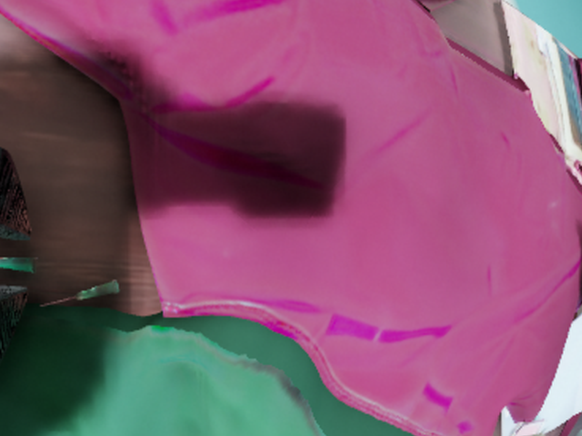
Q: Point (375, 343) is how far from the camera?
A: Somewhere near 10 in.
Q: Compute the depth of point (27, 274) in camera coordinates.
A: 7 in from the camera.
Q: Say the depth of the magenta garment at pixel (351, 171).
A: Its depth is about 10 in.
Q: Tell me how far it is between point (5, 277) and the magenta garment at pixel (351, 171).
A: Around 7 in.
